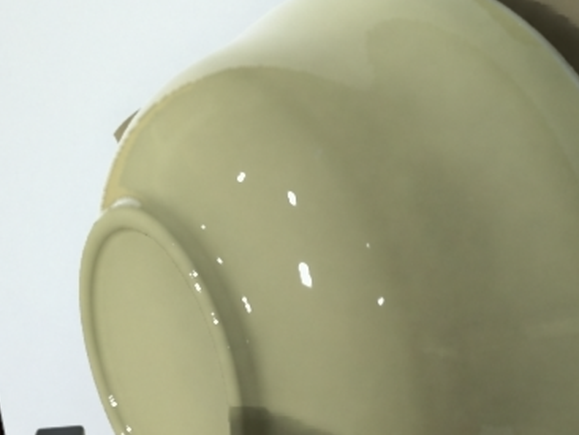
Q: Let me know whether the cream bowl seen at [363, 336] is farther from the camera than 75 millimetres.
A: yes
Q: Which is further into the scene, point [261, 416] or point [198, 41]?
A: point [198, 41]
Q: Estimate depth: point [285, 200].
A: ~168 millimetres
Q: Depth to point [154, 182], please.
A: ~189 millimetres
Q: In this picture, how far from the camera is point [337, 399]?
A: ~165 millimetres
